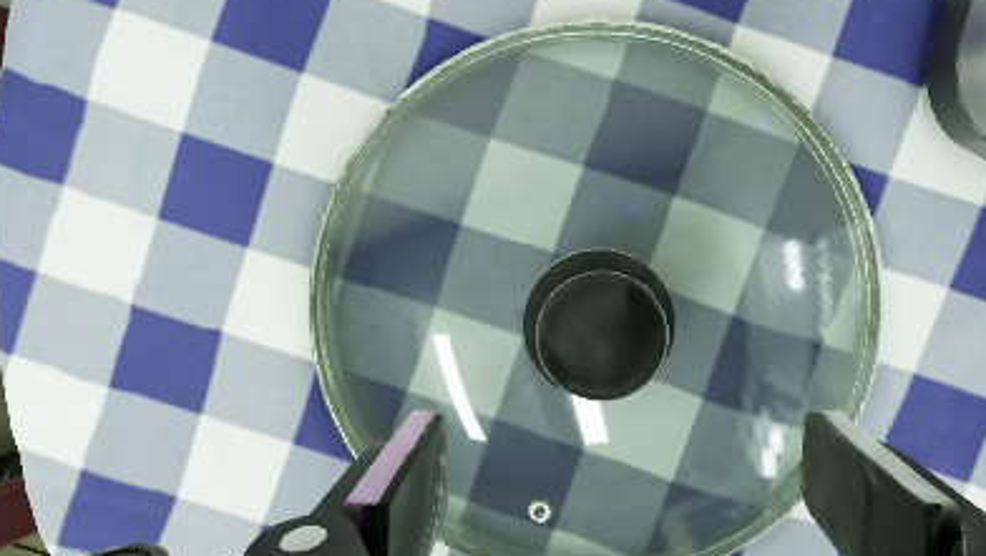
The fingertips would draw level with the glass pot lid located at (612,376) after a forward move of 5.5 centimeters.
